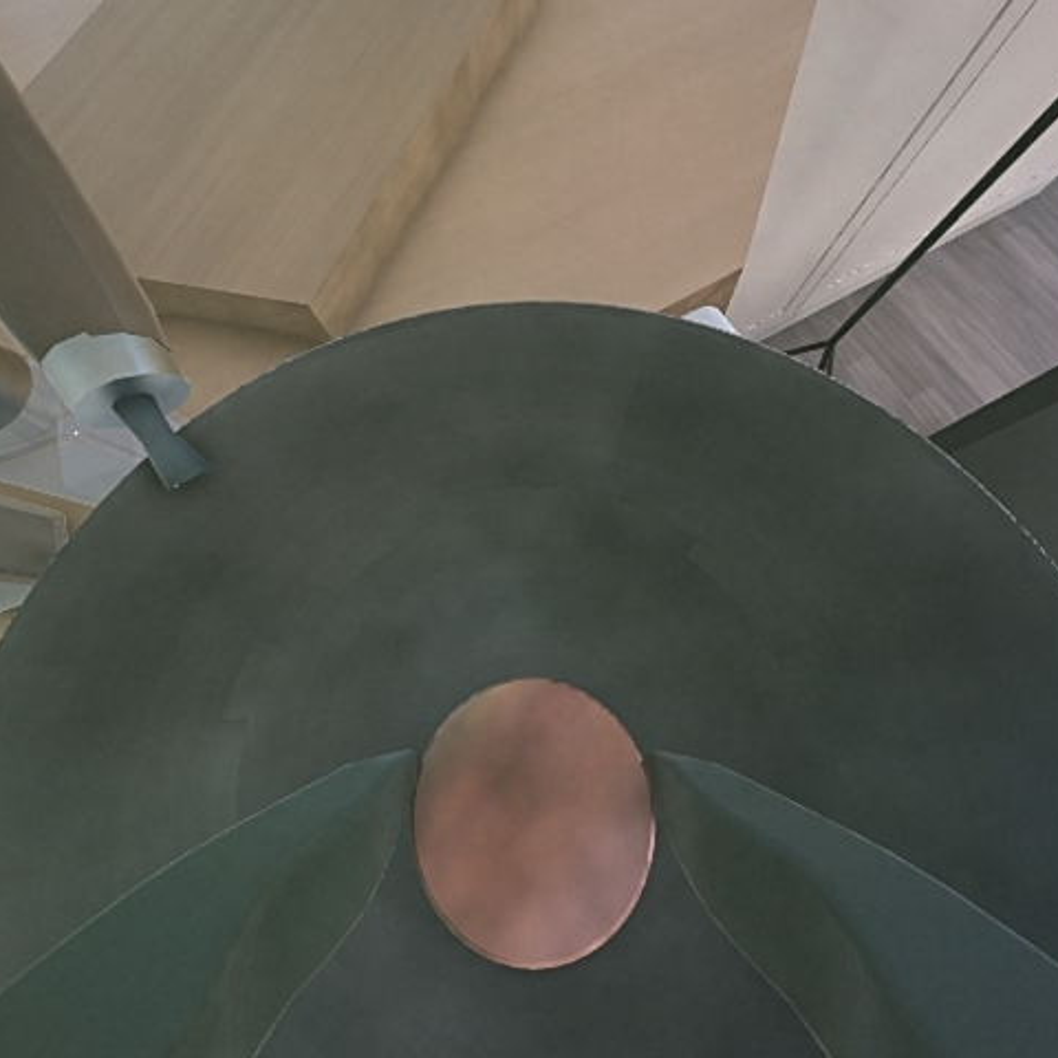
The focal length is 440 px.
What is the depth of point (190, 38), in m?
0.259
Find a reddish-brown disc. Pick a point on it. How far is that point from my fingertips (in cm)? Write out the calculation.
Where the fingertips would meet: pixel (532, 768), depth ≈ 11.3 cm
Reddish-brown disc: pixel (525, 889), depth ≈ 10.0 cm
Forward = object depth - fingertip depth = 10.0 - 11.3 = -1.3 cm
Right of the fingertips ≈ -0.2 cm
Down from the fingertips ≈ 2.1 cm
Distance = √(forward² + right² + down²) = √((-1.3)² + (-0.2)² + 2.1²) = 2.5 cm
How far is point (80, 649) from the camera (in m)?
0.118
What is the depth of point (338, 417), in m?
0.135
